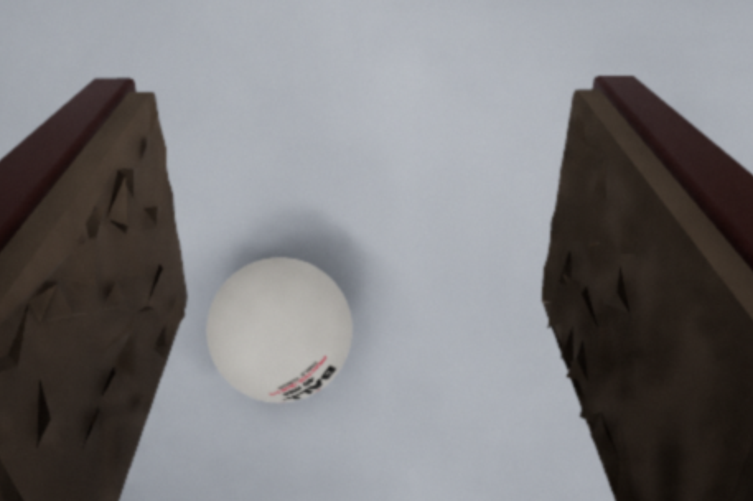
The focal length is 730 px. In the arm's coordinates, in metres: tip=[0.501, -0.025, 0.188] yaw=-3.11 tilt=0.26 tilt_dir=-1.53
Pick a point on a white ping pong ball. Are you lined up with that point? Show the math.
White ping pong ball: pixel (297, 335)
Spot straight below the gripper: (361, 96)
Gap right in the image ≈ -0.016 m
Gap up in the image ≈ -0.056 m
Image right, in the arm's axes = (cos(yaw), sin(yaw)) = (cos(-3.11), sin(-3.11)) = (-1.000, -0.032)
Image up, in the arm's axes = (-sin(yaw), cos(yaw)) = (0.032, -1.000)
Move = gap right × image right + gap up × image up = -0.016 × (-1.000, -0.032) + (-0.056) × (0.032, -1.000) = (0.014, 0.057) m
New position = tip + move = (0.501, -0.025) + (0.014, 0.057) = (0.515, 0.032) m
Distance to move = √(0.014² + 0.057²) = 0.059 m
Lined up (within 0.02 m)? 0.059 ≥ 0.02, so no
